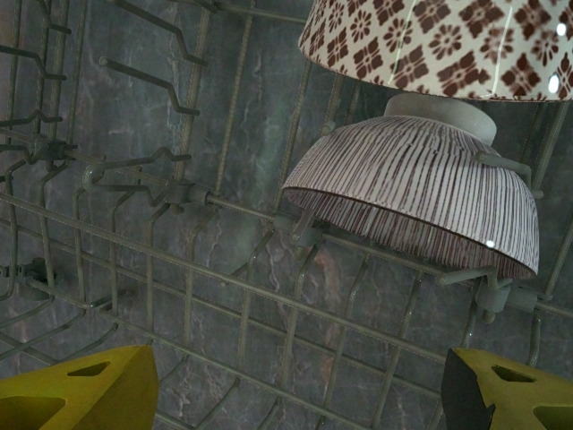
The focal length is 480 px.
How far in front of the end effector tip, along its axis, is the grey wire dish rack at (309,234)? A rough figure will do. About 15 cm, forward only.
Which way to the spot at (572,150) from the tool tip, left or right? Should be right.
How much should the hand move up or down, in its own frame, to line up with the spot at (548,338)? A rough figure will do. The gripper's vertical error to the spot at (548,338), expressed in its own frame, is 11 cm down.
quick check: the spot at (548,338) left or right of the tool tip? My answer: right.
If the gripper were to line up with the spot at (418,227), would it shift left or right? Looks like right.
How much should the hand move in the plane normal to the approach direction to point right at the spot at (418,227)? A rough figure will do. Move 6 cm right and 6 cm down.
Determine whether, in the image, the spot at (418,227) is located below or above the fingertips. The spot at (418,227) appears above the fingertips in the image.
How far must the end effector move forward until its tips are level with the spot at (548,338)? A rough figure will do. Approx. 14 cm.
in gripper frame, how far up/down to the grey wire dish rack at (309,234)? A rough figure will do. The gripper should go 6 cm down.
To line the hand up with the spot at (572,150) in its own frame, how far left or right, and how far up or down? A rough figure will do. The gripper should go 14 cm right and 2 cm down.
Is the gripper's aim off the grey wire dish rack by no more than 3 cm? No.
